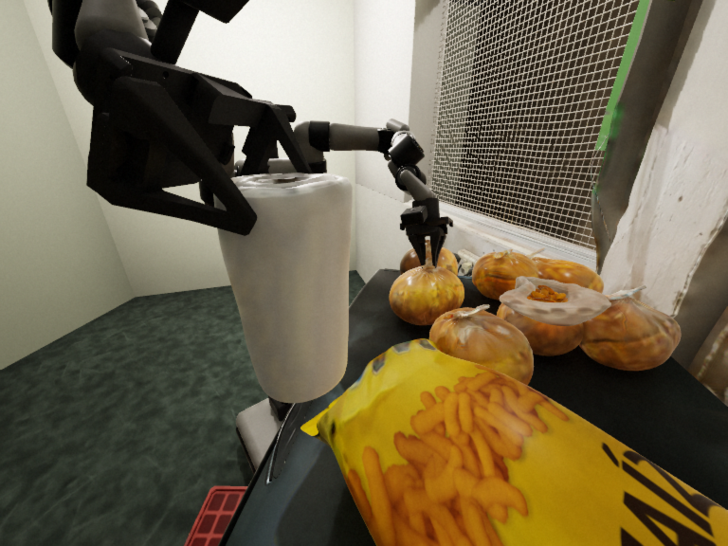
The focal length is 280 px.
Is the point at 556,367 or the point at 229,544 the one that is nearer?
the point at 229,544

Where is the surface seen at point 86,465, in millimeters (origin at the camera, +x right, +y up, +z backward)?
(-1322, -919, -1343)

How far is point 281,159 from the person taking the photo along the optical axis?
0.815 m

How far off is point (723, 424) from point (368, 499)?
1.727 feet

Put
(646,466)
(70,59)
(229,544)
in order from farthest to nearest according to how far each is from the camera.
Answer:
1. (229,544)
2. (646,466)
3. (70,59)

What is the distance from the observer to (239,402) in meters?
1.677

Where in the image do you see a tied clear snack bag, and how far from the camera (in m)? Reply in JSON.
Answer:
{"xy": [429, 299], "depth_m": 0.551}

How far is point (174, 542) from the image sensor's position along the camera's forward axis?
108.3 cm

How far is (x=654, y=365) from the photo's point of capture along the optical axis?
45.3cm

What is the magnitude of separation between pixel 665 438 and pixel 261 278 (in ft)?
1.813

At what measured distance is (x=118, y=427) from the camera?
1.524 m

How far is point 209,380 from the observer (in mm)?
1833

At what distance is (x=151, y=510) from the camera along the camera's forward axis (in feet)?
3.867

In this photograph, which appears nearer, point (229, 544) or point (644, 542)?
point (644, 542)

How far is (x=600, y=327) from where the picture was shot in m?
0.473

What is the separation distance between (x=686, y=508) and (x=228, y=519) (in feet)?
3.305

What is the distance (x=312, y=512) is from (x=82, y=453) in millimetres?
1846

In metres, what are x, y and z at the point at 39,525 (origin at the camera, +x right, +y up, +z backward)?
(-1.304, -1.014, -1.131)
